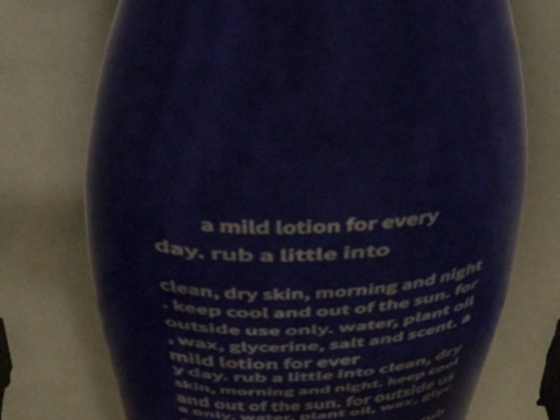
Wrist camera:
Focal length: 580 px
Input: in the picture how much farther away point 533,309 is than point 209,287
Round it.
Output: Along the depth axis, point 533,309 lies beyond point 209,287 by 5cm.
Input: Compare the depth of point 31,415 and point 80,220. Which is farther?
Output: For point 31,415 versus point 80,220, the deeper object is point 31,415.
Input: Report the depth value at point 346,414. Round it.
Output: Point 346,414 lies at roughly 7cm from the camera.
